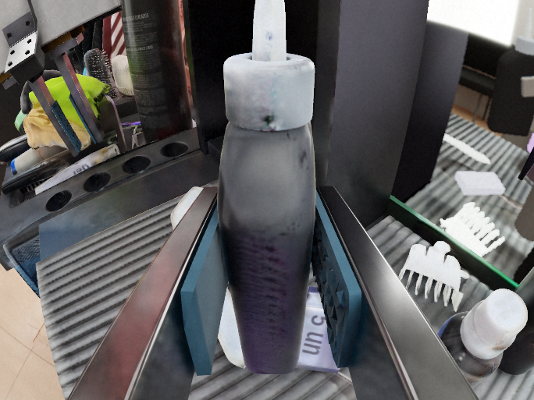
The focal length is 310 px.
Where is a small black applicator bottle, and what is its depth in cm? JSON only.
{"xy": [265, 236], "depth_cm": 6.2}
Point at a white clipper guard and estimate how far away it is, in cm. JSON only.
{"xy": [435, 259], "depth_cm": 21.5}
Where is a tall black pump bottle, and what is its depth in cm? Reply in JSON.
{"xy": [149, 74], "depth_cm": 35.6}
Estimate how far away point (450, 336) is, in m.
0.109
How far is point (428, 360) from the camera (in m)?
0.029
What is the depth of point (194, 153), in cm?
37.3
